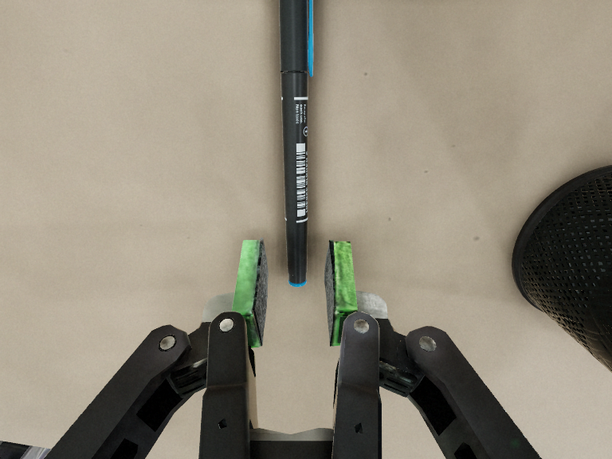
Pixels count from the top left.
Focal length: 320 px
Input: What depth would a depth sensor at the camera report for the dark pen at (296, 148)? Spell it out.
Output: one hundred thirty-two millimetres
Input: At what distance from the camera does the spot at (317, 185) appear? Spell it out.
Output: one hundred forty-nine millimetres
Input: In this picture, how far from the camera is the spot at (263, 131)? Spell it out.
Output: one hundred forty millimetres
